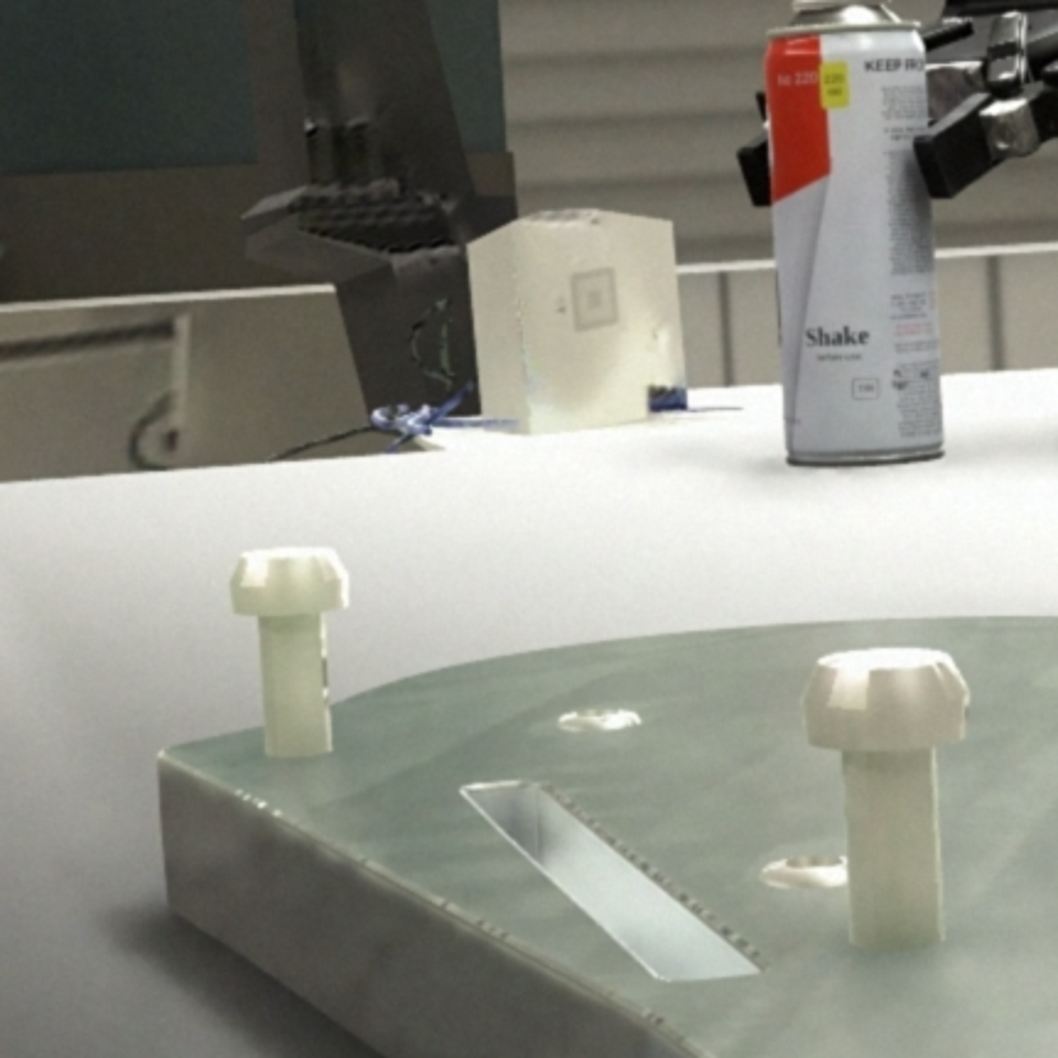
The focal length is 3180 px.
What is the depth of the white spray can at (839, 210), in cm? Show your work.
Physical span ~ 5.1 cm
Endpoints: (773, 214), (932, 206)
Span in the image = sqrt((932 - 773)**2 + (214 - 206)**2) = 159 px
Distance = focal length * physical span / span in the image = 3180 * 5.1 / 159 = 102.0 cm
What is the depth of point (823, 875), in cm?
30.6
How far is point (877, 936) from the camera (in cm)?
27.9
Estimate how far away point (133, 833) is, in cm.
46.4
